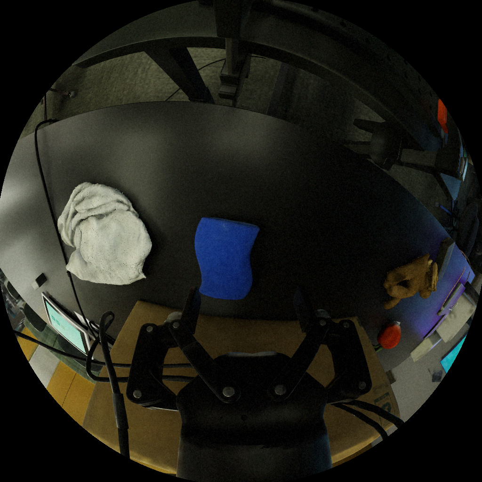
Operator: Which is more close to camera, the tablet or the white cloth?
Robot: That's the white cloth.
Operator: Hey, how wide's the blue sponge? Answer in mm.
Robot: Best guess: 65 mm.
Operator: Need depth of the blue sponge from the camera. Answer in mm.
Robot: It's about 183 mm away.
Operator: From the camera, how far is the brown moose? Answer in mm.
Robot: Estimated at 201 mm.
